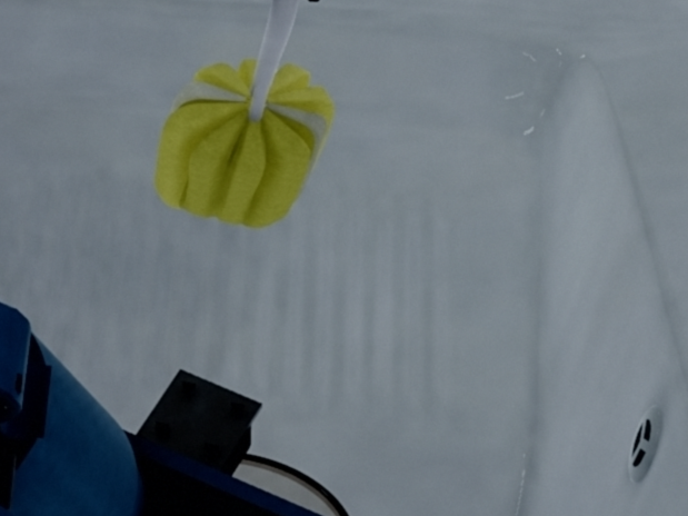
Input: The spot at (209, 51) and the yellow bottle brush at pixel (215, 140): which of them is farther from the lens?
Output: The spot at (209, 51)
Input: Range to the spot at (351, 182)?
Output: 1.061 m
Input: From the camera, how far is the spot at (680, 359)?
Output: 0.840 m
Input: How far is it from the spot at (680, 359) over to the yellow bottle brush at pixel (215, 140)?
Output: 0.178 m
